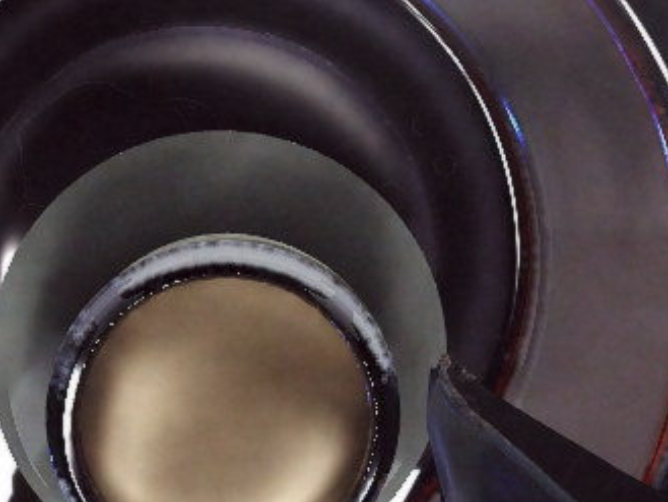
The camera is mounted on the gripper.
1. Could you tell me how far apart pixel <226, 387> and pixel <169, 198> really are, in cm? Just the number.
3.7
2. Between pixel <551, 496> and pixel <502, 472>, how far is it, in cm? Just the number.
1.0
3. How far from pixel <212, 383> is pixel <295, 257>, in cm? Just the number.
1.9
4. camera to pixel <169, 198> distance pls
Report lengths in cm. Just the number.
13.6
